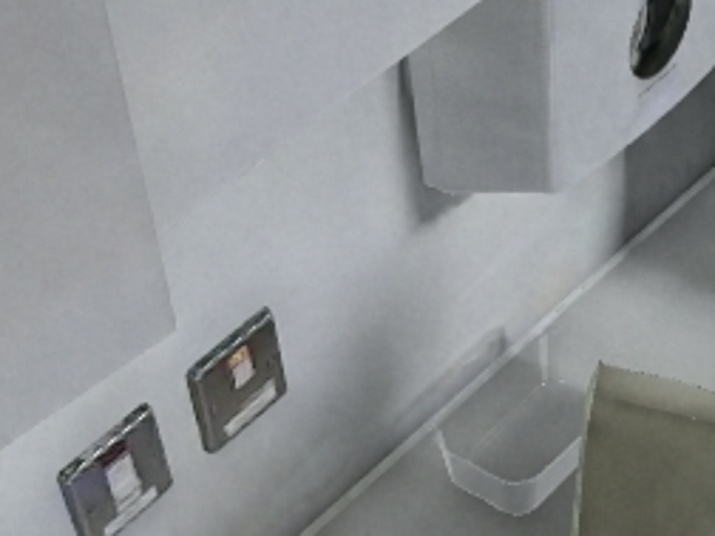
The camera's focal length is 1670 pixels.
- pixel (438,69) depth: 1232 millimeters
- the clear plastic tray at (497,443) depth estimate: 1442 millimeters
- extra camera distance pixel (685,106) compared to pixel (214,191): 926 millimeters
- distance camera to pixel (568,24): 1147 millimeters
- pixel (537,137) distance from viewpoint: 1205 millimeters
- sensor-to-pixel (168,182) distance: 659 millimeters
- pixel (95,151) distance from lens: 557 millimeters
- 3D distance between pixel (568,24) and the clear plastic tray at (497,443): 431 millimeters
